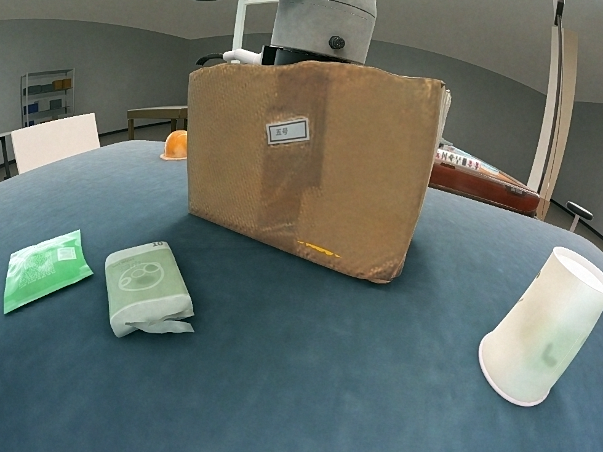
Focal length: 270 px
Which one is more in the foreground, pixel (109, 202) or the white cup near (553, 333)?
The white cup near (553, 333), it seems.
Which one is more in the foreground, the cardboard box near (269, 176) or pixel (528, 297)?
Pixel (528, 297), it seems.
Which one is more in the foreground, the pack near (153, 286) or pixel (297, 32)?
The pack near (153, 286), it seems.
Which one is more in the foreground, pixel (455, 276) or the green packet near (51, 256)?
The green packet near (51, 256), it seems.
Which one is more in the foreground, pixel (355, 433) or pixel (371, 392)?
Pixel (355, 433), it seems.
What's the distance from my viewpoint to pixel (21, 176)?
Roughly 352 millimeters.
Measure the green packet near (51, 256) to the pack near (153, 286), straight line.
Estimated: 131 millimeters.
